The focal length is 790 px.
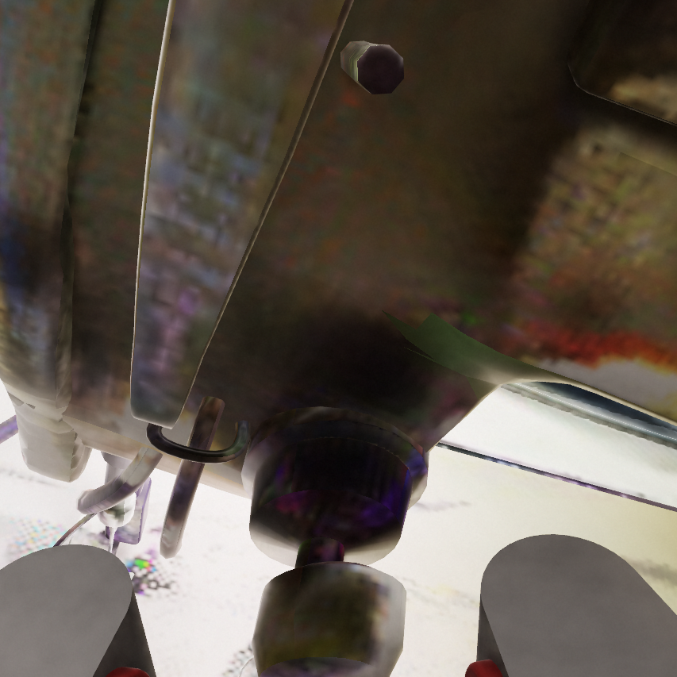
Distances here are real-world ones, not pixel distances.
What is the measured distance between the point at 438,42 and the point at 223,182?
3.6 centimetres

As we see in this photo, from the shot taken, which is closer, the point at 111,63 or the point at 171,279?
the point at 171,279

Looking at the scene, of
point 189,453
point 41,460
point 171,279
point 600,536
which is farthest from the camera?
point 600,536

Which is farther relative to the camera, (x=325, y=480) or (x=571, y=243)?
(x=325, y=480)

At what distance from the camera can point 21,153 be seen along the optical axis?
9.6cm

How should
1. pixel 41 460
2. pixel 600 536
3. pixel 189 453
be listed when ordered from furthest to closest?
pixel 600 536 > pixel 41 460 > pixel 189 453

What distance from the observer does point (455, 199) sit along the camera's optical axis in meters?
0.09

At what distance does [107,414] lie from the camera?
0.452 ft

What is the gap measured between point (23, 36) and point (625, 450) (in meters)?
0.32

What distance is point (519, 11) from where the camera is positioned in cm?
8.0

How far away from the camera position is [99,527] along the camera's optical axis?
0.774ft

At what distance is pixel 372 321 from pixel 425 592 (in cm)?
18.4

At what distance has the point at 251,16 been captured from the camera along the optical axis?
52 millimetres

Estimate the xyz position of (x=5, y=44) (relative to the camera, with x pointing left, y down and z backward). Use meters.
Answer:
(0.036, -0.032, -0.088)

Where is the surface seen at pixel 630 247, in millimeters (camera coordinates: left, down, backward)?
(-33, -10, -89)

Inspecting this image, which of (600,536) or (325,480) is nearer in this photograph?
(325,480)

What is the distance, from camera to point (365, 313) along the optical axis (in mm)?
104

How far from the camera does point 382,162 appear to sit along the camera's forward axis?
0.09 meters

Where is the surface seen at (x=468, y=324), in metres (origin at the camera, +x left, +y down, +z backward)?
(-0.016, -0.002, -0.098)

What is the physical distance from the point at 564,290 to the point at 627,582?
0.113ft

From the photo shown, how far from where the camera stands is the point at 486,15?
81 mm

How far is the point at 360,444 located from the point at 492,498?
200 millimetres
